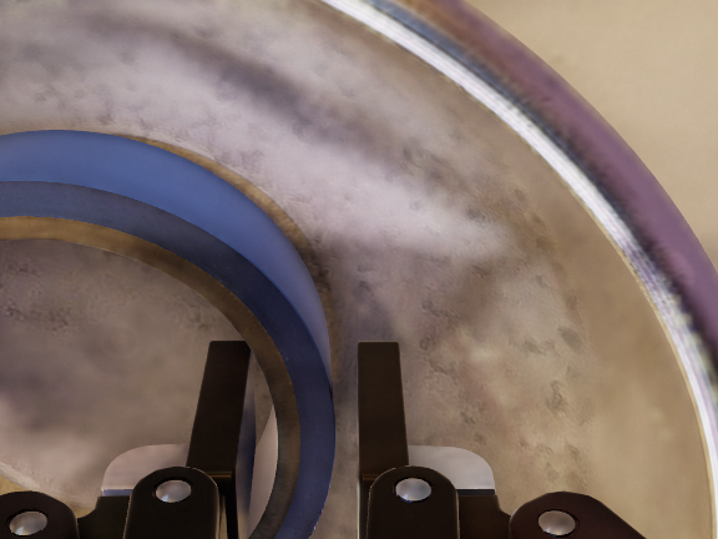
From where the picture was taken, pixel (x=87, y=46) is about 7.1 in away.
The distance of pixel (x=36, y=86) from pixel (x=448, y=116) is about 2.8 in.
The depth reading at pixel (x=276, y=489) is 7.8 in.
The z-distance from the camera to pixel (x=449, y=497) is 5.9 in.
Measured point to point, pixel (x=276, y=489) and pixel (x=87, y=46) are 3.2 in apart.
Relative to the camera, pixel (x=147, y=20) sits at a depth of 6.8 in.
